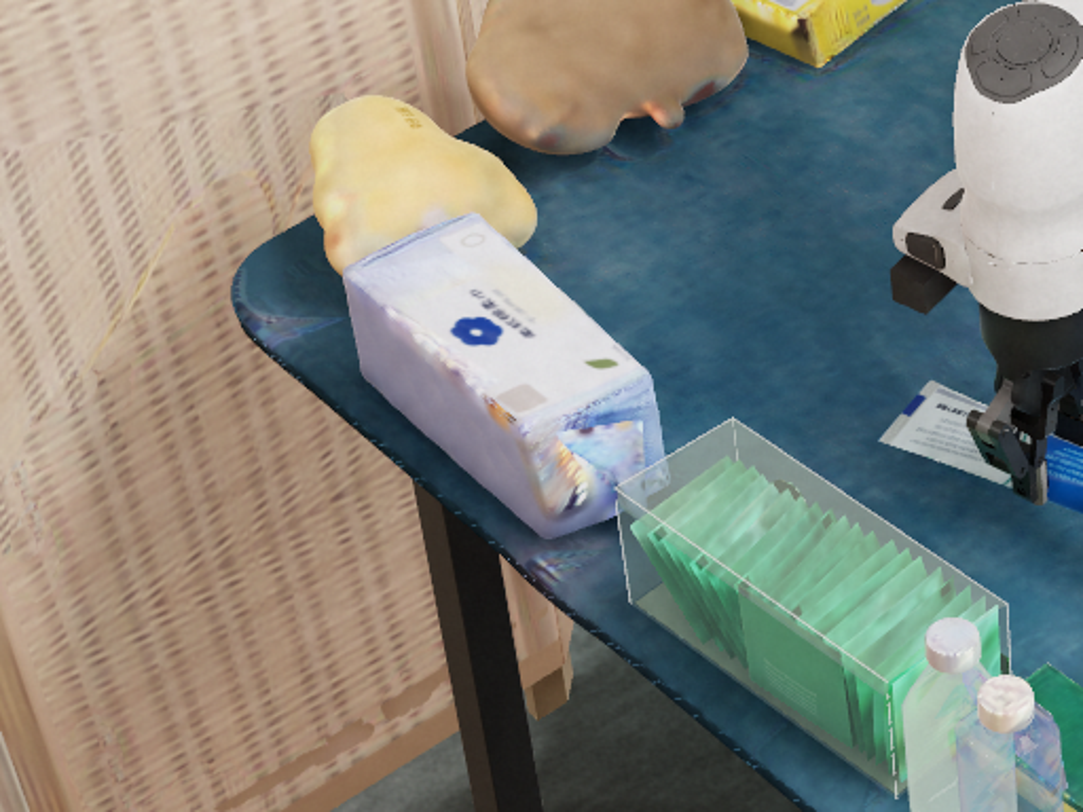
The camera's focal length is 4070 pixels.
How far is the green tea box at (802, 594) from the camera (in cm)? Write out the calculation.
Actual size ≈ 13.6 cm
Opposite edges: (738, 682), (866, 507)
Apparent size = √((866 - 738)² + (682 - 507)²) = 217 px
Distance from the camera = focal length · actual size / apparent size = 4070 · 13.6 / 217 = 255.1 cm
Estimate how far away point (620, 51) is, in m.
2.86
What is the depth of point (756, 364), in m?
2.73
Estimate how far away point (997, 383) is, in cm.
245.0
